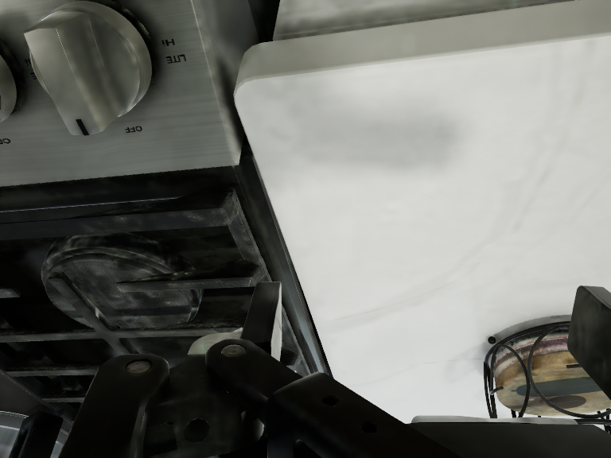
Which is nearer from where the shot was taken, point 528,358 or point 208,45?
point 208,45

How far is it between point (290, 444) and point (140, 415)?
27mm

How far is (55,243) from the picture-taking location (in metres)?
0.399

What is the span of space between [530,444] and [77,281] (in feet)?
1.216

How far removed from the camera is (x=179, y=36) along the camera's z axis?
0.812ft

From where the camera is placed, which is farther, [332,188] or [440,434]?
[332,188]

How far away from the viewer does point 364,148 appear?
282 mm

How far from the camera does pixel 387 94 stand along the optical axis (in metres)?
0.255

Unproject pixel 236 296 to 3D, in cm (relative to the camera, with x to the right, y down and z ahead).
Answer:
(-5.6, 5.6, 44.5)

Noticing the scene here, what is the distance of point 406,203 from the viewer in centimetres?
31.3

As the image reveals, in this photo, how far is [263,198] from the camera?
1.029 feet

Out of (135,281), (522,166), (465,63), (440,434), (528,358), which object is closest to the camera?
(440,434)

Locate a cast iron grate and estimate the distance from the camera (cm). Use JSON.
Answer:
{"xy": [221, 203], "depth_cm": 28.7}

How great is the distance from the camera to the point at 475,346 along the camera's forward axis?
43.9 centimetres

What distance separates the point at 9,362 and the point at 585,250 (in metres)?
0.468

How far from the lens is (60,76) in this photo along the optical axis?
220mm

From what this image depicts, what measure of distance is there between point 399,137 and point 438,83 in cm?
3.6

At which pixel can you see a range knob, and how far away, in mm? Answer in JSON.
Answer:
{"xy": [65, 59], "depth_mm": 215}

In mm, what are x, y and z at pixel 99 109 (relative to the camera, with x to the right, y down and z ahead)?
(-89, -51, 233)
